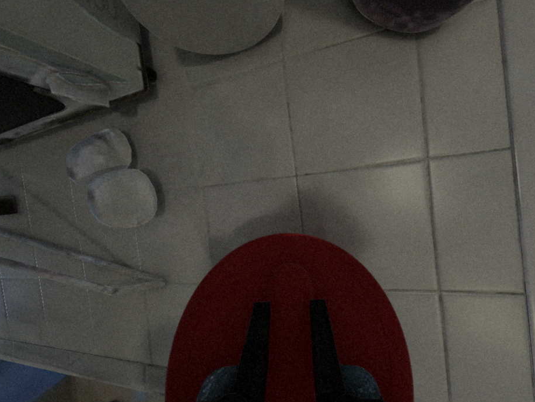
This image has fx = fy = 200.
* **the thin metal bar at (10,263) lateral offset from jaws (mm; count right as positive):** -265
* **jaw tips to the thin metal bar at (10,263) forward along the tool axis (mm):** 85
